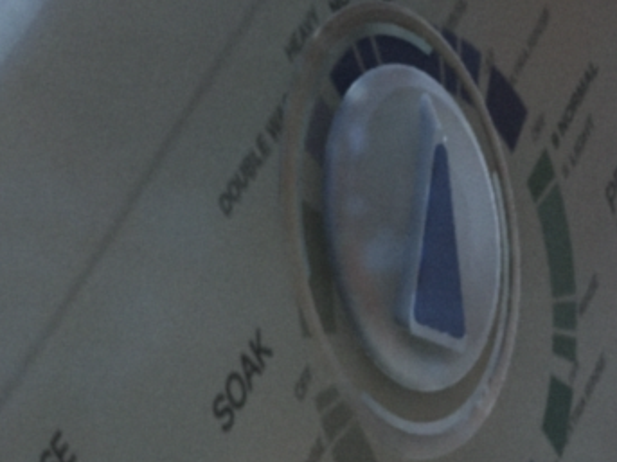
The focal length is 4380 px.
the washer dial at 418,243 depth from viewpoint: 67.9 centimeters
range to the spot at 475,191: 70.3 centimeters
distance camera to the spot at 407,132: 68.6 centimeters
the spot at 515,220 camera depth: 72.1 centimeters
